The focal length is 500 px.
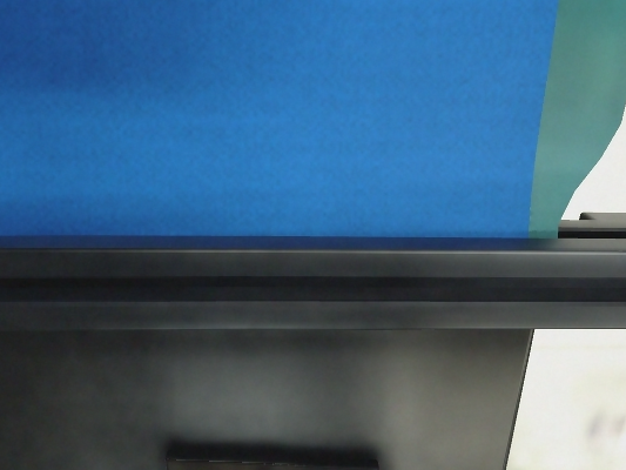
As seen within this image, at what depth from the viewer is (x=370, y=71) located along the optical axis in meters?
0.104

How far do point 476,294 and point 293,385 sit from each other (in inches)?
2.37

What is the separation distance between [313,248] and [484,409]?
85 millimetres

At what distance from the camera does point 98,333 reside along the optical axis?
0.439ft

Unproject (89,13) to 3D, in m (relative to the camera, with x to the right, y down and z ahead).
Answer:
(-0.044, -0.044, 0.099)

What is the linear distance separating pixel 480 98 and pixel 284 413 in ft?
0.333

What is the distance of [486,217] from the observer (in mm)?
112

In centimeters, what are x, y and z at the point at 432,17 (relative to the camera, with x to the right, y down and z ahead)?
(2.4, -4.4, 10.1)

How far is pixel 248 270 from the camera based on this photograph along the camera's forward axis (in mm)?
103

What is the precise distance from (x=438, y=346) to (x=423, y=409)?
22mm

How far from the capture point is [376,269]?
0.343ft

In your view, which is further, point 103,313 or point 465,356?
point 465,356

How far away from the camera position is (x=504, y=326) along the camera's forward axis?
11.1 cm

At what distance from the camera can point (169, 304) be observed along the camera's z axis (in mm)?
106

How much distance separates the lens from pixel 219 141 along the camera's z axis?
0.105 meters

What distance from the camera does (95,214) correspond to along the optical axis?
106mm

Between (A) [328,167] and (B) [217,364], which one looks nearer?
(A) [328,167]

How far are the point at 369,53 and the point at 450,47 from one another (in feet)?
0.056

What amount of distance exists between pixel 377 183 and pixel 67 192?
0.066 meters

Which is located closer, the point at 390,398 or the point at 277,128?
the point at 277,128

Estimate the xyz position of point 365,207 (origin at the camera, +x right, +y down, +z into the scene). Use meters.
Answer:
(0.012, -0.006, 0.110)
